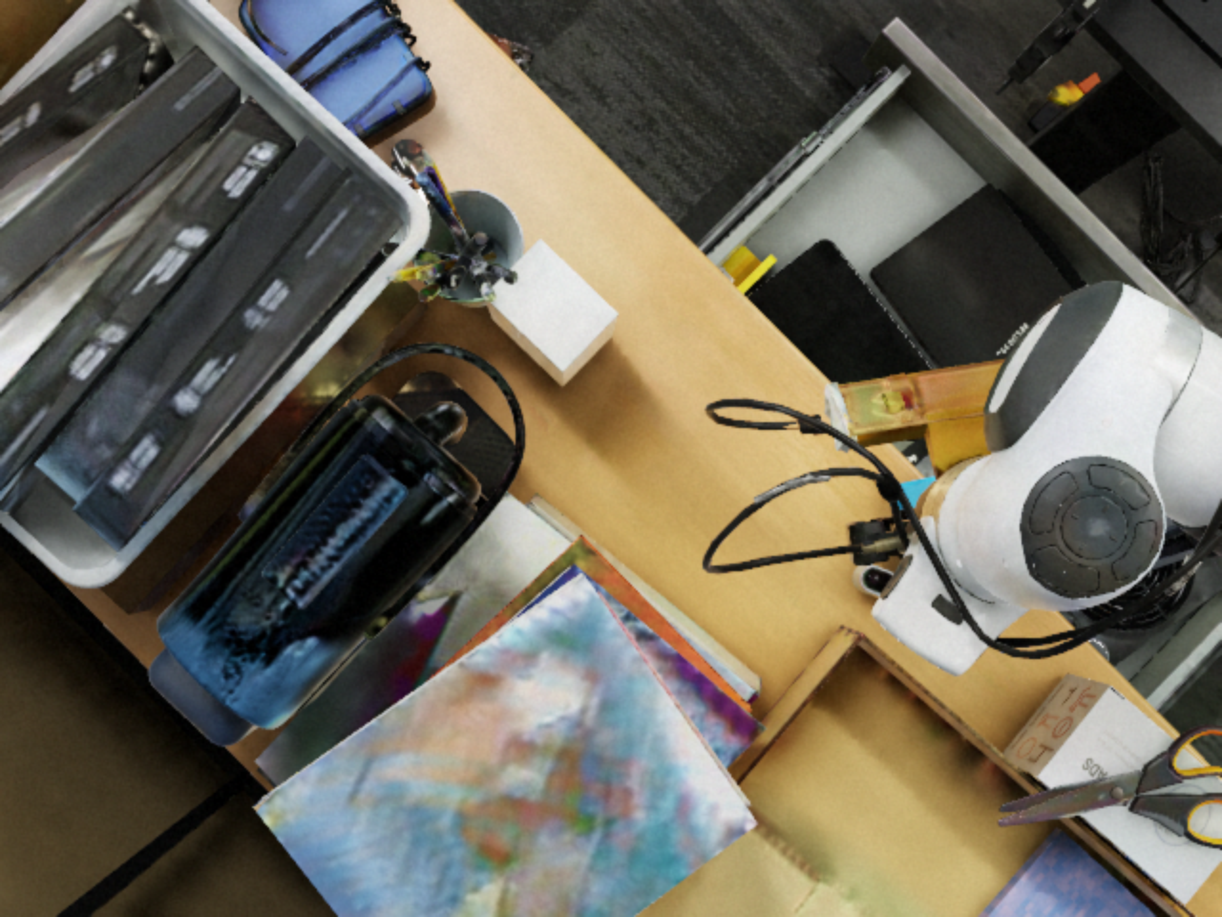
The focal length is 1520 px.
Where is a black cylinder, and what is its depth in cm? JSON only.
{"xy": [277, 642], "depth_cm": 89.7}
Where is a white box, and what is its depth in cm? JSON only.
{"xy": [1089, 734], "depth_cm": 104.1}
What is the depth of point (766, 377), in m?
1.136
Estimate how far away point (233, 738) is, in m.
0.969
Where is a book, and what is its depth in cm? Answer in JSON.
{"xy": [518, 814], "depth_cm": 88.0}
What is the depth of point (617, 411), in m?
1.131
